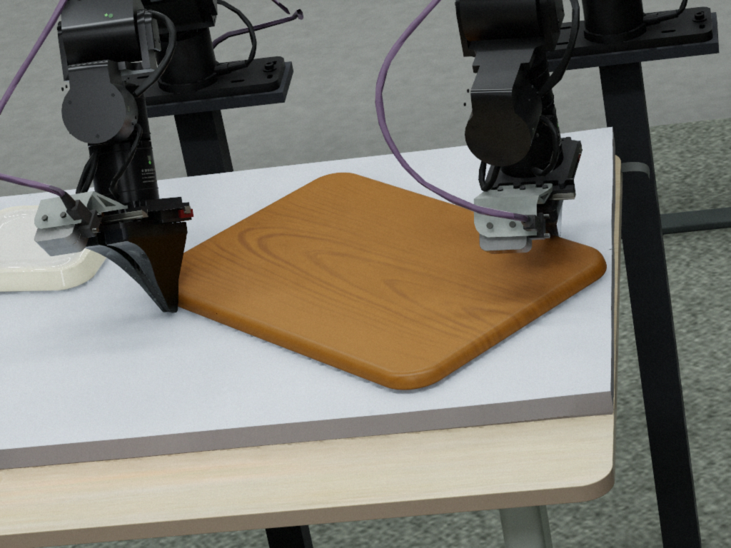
From the viewpoint of this photo, the brown wooden slab at 348,265 is 2.37 m away.
Measured point to point, the brown wooden slab at 348,265 and the surface at 551,457 are 0.35 m apart.
The image puts the surface at 524,447 at a depth of 2.12 m.
The real-world distance between the surface at 186,462 and the surface at 323,193 is approximately 0.42 m.
A straight line from the surface at 488,217 to the surface at 524,447 would be 0.22 m long.
Between the surface at 551,457 and the surface at 323,193, the more distant from the lens is the surface at 323,193.
The surface at 488,217 lies at roughly 2.23 m from the camera.
